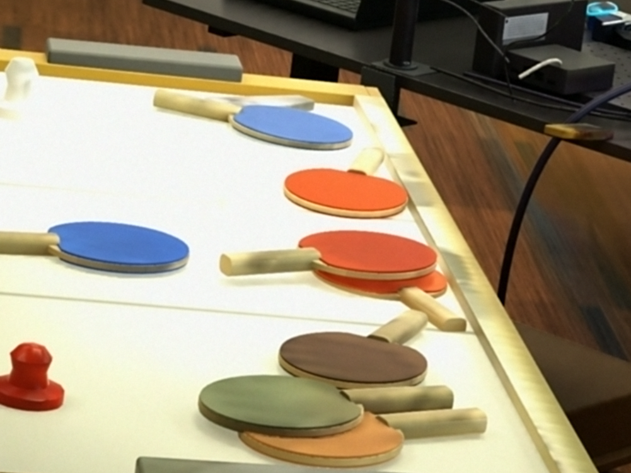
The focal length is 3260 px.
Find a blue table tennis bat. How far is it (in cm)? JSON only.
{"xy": [305, 124], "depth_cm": 414.9}
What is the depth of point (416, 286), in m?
3.562
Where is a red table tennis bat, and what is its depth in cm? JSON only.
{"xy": [358, 190], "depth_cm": 387.7}
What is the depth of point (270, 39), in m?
4.786
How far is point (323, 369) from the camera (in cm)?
321.7
